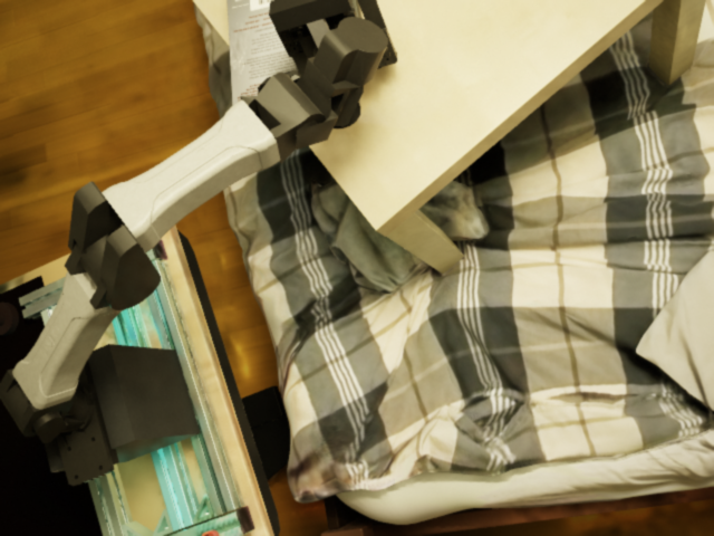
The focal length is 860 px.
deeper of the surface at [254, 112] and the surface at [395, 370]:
the surface at [395, 370]
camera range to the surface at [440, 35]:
3.7 feet
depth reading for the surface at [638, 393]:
4.5 feet
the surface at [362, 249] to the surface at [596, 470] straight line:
1.7 feet
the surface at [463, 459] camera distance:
4.7 feet
